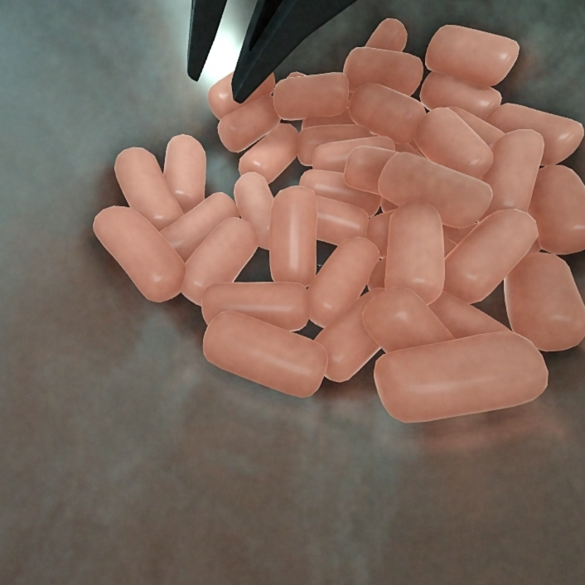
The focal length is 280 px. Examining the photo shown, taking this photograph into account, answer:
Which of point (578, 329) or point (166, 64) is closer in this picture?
point (578, 329)

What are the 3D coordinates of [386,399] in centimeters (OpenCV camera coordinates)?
(2.4, 2.7, 7.1)

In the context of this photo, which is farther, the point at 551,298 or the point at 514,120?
the point at 514,120

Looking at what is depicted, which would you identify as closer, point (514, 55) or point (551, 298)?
point (551, 298)

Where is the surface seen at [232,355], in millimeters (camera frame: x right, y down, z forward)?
(-18, 19, 81)

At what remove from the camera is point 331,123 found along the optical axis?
0.15 m

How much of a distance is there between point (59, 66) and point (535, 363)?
0.589 ft

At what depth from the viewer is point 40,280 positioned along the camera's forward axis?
0.229ft

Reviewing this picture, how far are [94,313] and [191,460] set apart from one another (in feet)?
0.18

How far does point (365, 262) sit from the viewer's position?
0.343 feet

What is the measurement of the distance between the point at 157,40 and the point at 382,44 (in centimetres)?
11.2

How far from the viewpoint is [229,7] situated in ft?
0.47

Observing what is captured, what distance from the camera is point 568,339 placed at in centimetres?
8.4

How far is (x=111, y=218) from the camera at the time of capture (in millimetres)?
95

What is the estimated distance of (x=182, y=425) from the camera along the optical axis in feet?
0.18

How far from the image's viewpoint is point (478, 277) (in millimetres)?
92

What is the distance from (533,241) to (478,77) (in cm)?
9.1
